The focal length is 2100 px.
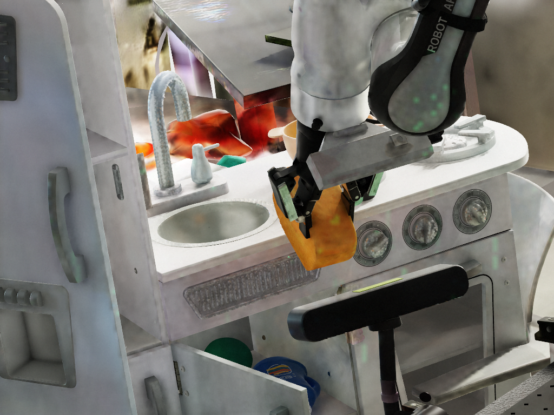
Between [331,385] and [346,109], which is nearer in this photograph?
[346,109]

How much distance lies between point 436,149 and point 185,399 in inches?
18.75

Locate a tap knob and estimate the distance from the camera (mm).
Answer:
(200, 173), 2717 mm

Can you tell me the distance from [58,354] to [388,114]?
19.08 inches

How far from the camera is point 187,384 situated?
2507mm

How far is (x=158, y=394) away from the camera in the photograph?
2484 mm

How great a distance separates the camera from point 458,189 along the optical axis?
2650 millimetres

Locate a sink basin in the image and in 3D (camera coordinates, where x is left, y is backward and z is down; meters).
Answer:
(243, 223), at (0.043, -2.675, 0.021)

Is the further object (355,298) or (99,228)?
(99,228)

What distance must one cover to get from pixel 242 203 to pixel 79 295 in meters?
0.48

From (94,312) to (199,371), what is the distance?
0.28 m

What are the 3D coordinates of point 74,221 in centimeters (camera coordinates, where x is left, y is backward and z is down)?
(21.2, -219.9, 1.4)

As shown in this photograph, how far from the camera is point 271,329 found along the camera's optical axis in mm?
2831

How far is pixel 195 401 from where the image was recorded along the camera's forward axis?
2506mm

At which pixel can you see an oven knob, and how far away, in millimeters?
(375,245), 2590 millimeters

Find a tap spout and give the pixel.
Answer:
[179, 95]

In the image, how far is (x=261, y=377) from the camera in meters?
2.38

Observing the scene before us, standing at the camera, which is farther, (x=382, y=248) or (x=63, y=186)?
(x=382, y=248)

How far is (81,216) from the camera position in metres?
2.19

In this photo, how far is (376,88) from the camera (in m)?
2.13

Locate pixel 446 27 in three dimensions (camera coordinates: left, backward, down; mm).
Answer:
(-167, -2077, -179)
